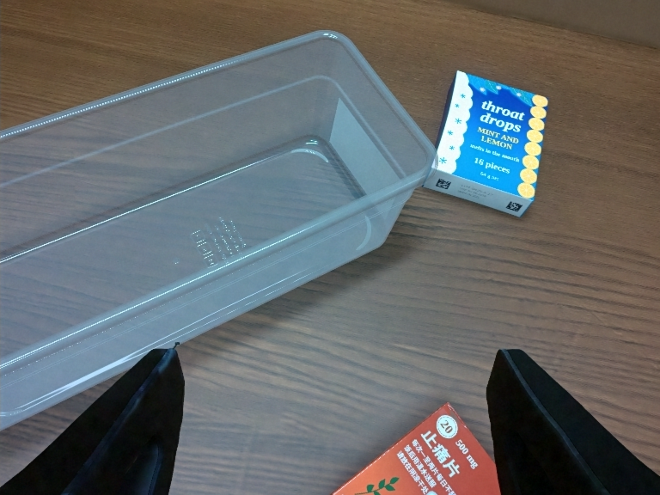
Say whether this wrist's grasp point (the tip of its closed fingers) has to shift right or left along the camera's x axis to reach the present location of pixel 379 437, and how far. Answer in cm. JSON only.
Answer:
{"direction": "right", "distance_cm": 3.0}

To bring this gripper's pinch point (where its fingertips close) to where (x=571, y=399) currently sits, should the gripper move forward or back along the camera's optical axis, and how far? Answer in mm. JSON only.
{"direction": "back", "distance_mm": 21}

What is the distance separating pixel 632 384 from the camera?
0.377 metres

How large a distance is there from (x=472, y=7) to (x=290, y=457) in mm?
463

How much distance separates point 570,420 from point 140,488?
7.2cm

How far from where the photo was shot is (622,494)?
2.63 inches

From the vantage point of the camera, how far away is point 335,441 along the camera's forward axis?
337 mm

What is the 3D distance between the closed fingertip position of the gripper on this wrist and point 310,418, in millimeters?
247

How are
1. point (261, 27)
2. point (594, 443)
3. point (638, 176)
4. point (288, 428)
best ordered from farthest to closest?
point (261, 27), point (638, 176), point (288, 428), point (594, 443)

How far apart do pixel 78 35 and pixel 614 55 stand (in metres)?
0.507

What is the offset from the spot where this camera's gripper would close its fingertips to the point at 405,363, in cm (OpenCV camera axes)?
(5.0, 5.2, 25.7)

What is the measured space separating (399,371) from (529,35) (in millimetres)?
376

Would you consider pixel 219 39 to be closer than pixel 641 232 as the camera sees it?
No

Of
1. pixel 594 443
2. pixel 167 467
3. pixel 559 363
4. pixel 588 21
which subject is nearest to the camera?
pixel 594 443

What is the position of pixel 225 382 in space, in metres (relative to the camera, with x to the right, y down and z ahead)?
(-0.066, 0.086, 0.346)

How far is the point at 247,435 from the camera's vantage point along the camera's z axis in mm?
333

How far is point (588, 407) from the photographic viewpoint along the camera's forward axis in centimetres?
36.5

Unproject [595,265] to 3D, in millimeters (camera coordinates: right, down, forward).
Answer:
(205, 14, 420)

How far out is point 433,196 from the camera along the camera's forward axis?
434 millimetres

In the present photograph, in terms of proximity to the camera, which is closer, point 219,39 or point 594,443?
point 594,443

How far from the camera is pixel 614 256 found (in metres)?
0.426

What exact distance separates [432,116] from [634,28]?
246 mm

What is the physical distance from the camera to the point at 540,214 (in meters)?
0.438

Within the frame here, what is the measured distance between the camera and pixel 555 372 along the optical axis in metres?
0.374

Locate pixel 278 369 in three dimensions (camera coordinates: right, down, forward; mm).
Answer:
(-33, 80, 354)

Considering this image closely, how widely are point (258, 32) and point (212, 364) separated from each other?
312mm

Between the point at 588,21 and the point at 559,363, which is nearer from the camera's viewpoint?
the point at 559,363
